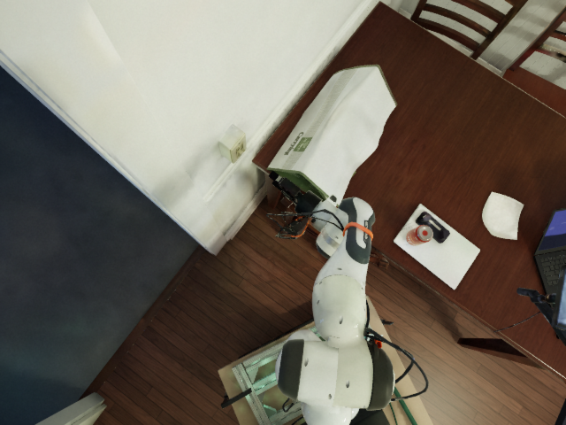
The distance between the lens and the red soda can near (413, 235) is 1.41 m.
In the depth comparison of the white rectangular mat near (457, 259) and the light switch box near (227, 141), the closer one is the light switch box.
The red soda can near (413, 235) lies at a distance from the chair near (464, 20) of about 1.16 m.
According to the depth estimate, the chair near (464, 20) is 1.83 m from the camera.
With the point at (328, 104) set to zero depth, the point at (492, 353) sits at 0.37 m.
